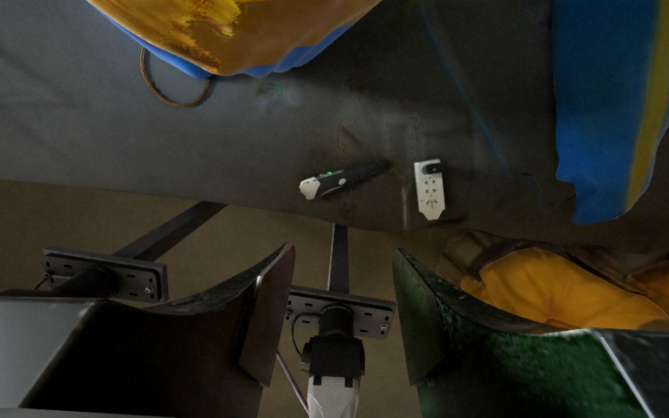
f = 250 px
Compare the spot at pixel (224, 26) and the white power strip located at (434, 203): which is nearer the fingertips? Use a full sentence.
Comparing distances from the fingertips to the spot at pixel (224, 26) and to the white power strip located at (434, 203), the shorter one belongs to the spot at pixel (224, 26).
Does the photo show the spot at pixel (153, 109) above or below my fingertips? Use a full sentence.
The spot at pixel (153, 109) appears above the fingertips in the photo.
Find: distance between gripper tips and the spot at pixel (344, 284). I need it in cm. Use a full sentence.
Distance from the claw tips to the spot at pixel (344, 284) is estimated at 41.6 centimetres.
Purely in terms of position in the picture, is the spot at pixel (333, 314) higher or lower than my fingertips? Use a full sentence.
The spot at pixel (333, 314) is lower in the picture.
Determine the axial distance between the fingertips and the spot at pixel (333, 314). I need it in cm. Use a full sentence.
The forward distance from the fingertips along the gripper's pointing direction to the spot at pixel (333, 314) is 7.3 centimetres.
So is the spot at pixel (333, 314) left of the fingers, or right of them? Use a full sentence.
Relative to the gripper, the spot at pixel (333, 314) is on the left.
